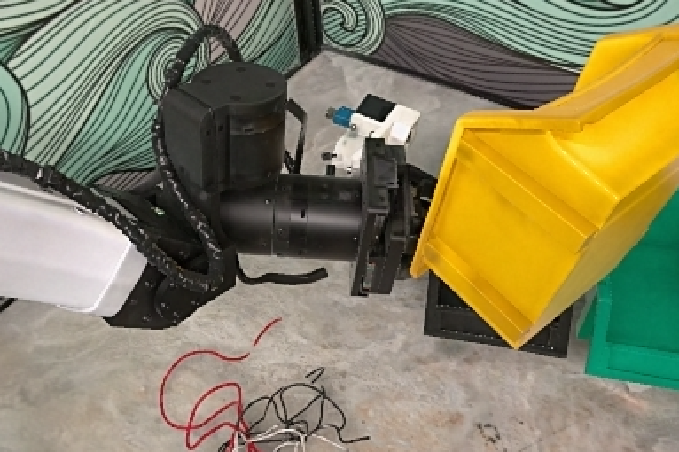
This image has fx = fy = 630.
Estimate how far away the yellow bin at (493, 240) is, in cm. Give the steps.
Actual size ≈ 17.9 cm
Edge pixels: (458, 294), (672, 23)
Apparent size = √((672 - 458)² + (294 - 23)²) = 345 px
Depth = focal length · actual size / apparent size = 630 · 17.9 / 345 = 32.7 cm
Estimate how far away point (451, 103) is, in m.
0.847
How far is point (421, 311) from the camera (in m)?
0.616
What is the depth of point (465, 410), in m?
0.539
